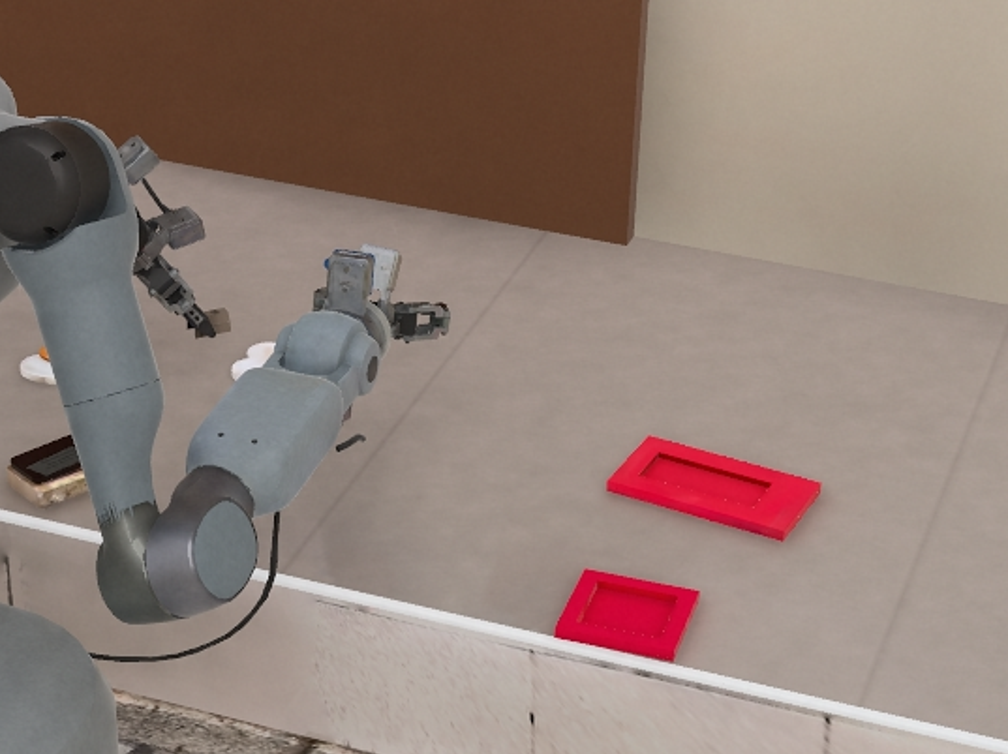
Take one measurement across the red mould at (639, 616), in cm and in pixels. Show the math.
True span ≈ 12.2 cm
Opposite edges: (567, 602), (686, 626)
Apparent span = √((686 - 567)² + (626 - 602)²) = 121 px
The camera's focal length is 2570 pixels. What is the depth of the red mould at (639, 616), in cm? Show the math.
Distance = focal length × true span / apparent span = 2570 × 12.2 / 121 = 259.1 cm
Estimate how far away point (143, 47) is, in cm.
340.3
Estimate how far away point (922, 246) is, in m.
3.155
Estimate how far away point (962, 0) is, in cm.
298.8
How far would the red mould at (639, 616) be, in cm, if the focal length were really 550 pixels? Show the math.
Distance = focal length × true span / apparent span = 550 × 12.2 / 121 = 55.5 cm
